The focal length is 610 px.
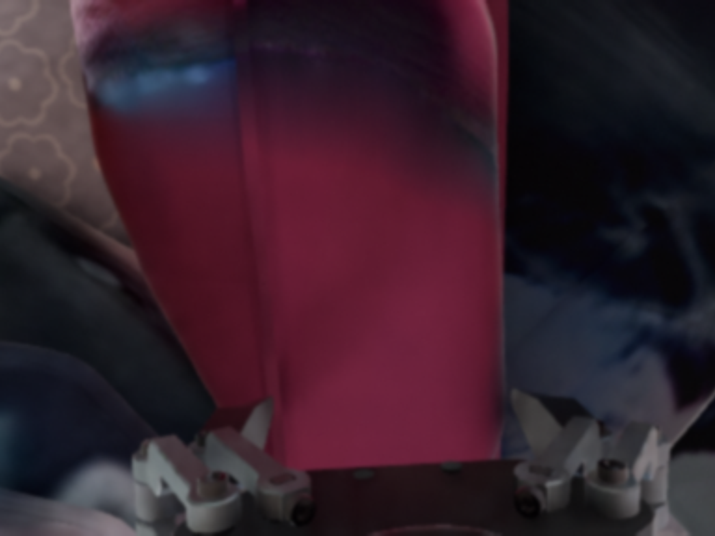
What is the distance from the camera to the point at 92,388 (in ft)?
0.865

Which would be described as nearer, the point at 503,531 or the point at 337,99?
the point at 503,531

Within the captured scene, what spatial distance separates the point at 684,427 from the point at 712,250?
0.278ft

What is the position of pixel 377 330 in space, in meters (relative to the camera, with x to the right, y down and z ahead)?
(0.006, 0.021, 0.200)

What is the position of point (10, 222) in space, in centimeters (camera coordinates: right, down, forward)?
(-16.9, -2.2, 30.5)

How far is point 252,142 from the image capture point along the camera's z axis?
23.4 cm

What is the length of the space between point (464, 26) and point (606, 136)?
12.2 centimetres

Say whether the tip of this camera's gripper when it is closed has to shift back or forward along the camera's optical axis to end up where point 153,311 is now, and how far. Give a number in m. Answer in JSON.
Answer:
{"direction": "forward", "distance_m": 0.076}

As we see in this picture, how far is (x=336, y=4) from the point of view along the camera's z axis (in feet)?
0.577

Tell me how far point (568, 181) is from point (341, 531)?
217 millimetres

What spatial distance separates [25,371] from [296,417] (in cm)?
12.0

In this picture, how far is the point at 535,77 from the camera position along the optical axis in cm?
26.6

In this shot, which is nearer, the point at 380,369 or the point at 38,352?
the point at 380,369

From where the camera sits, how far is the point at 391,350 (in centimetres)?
20.1

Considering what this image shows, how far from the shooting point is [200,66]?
239mm

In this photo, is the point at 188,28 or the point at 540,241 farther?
the point at 540,241

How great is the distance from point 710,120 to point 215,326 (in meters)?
0.236

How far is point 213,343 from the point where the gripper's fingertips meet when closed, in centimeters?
8.8

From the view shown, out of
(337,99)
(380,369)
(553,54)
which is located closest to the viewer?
(337,99)

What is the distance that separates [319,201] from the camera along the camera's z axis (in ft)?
0.623

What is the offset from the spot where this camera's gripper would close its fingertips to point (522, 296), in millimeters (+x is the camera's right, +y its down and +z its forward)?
(72, -34, 77)

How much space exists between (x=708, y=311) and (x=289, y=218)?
0.657 feet

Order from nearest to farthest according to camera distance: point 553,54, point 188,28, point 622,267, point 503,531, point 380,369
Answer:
point 503,531 → point 380,369 → point 188,28 → point 553,54 → point 622,267

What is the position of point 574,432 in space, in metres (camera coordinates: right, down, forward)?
(0.051, 0.039, 0.140)

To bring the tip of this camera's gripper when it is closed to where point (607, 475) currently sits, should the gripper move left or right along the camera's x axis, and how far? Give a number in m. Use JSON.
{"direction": "right", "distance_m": 0.034}

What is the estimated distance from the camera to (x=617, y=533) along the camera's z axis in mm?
107

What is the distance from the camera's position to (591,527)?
0.358ft
